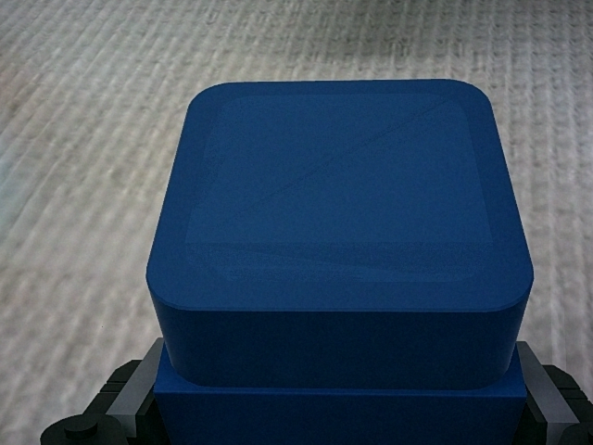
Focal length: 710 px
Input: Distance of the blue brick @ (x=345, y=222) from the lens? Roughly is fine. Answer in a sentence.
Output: The depth of the blue brick @ (x=345, y=222) is 5 in.
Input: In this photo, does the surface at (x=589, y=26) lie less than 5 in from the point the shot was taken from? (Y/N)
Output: N
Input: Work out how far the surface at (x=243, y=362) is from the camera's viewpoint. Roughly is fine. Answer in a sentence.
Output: Relative to the camera, the surface at (x=243, y=362) sits at a depth of 5 in.
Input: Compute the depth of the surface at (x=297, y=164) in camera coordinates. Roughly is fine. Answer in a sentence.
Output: The camera depth at the surface at (x=297, y=164) is 5 in.
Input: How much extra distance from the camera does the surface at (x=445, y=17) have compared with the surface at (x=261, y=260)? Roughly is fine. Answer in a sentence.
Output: The distance from the camera to the surface at (x=445, y=17) exceeds that to the surface at (x=261, y=260) by 9 in.
